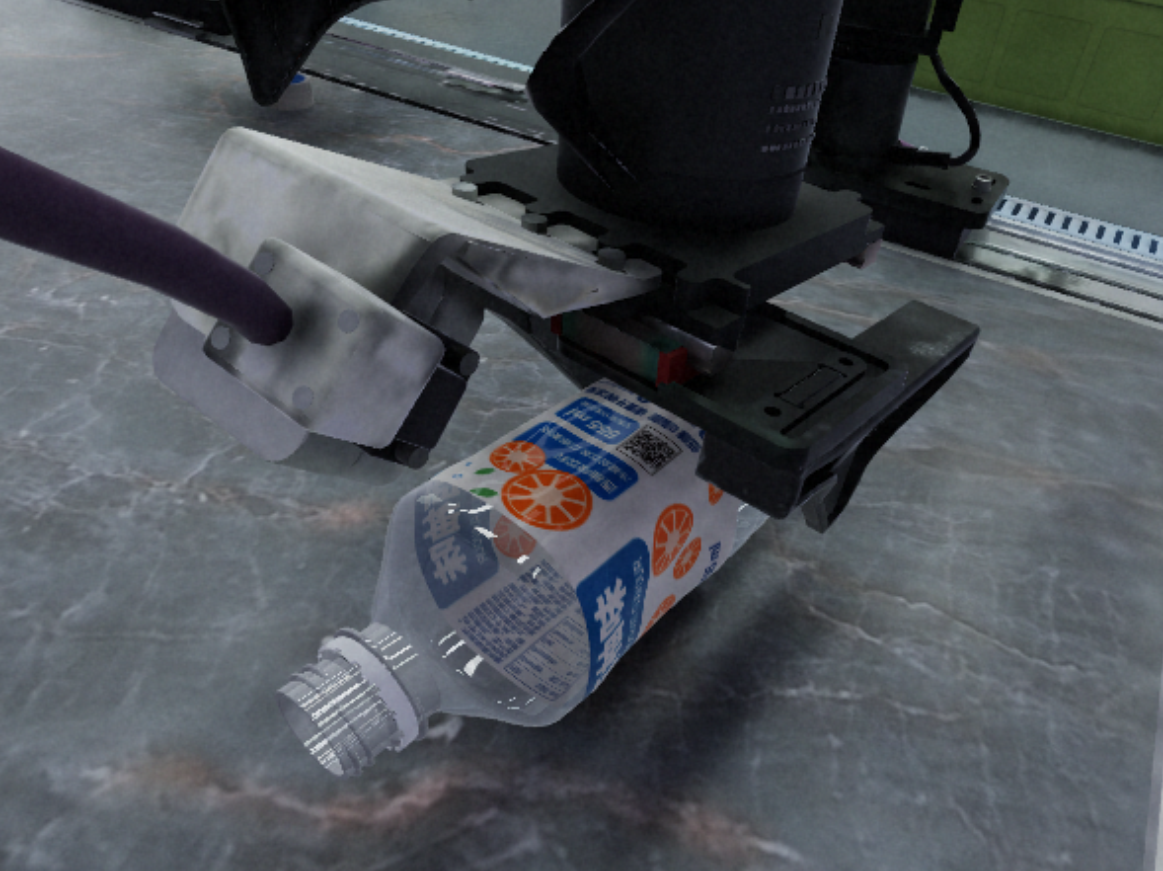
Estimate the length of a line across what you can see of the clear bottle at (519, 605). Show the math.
Real size ≈ 6.8 cm
Edges: (408, 493), (598, 685)
Size in the image = √((598 − 408)² + (685 − 493)²) = 270 px
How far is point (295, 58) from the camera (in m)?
0.50
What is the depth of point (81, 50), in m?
0.59
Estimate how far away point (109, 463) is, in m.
0.28
